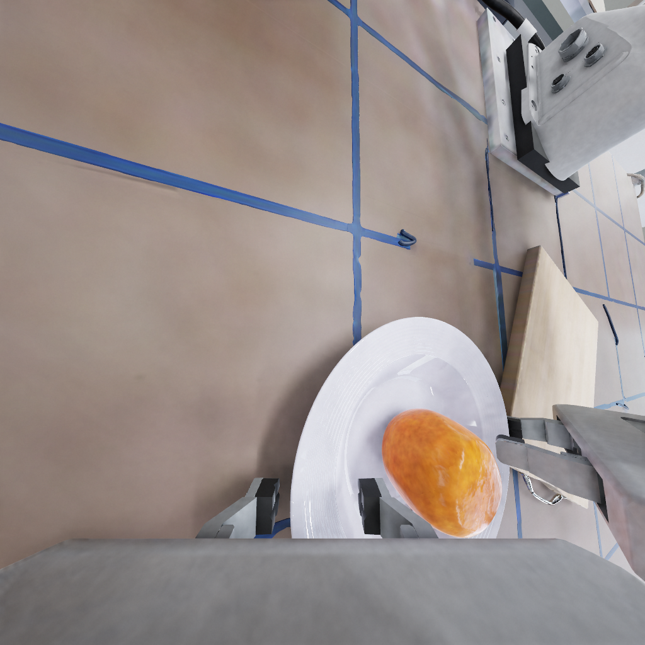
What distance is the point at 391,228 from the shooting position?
0.210 metres

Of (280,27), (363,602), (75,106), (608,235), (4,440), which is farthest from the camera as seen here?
(608,235)

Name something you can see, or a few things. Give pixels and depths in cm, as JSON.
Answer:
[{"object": "orange", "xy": [450, 477], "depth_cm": 11.4}]

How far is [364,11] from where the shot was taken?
8.84 inches

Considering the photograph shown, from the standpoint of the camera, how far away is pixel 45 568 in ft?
0.201

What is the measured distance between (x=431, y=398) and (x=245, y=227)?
0.231 metres

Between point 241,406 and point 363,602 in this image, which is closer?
point 363,602

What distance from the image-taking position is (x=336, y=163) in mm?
189

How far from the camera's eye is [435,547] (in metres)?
0.068

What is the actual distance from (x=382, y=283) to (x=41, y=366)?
0.234 meters

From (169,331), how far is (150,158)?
114 millimetres

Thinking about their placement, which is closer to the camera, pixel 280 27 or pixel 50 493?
pixel 50 493

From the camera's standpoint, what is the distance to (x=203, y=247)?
5.37 inches

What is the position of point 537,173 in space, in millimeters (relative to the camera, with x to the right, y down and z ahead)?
(362, -251, 331)

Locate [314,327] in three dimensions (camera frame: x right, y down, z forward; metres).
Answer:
(-0.007, 0.004, 0.164)

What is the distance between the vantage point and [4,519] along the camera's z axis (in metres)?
0.092

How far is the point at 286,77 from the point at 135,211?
17.9cm

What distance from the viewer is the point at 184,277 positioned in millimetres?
130
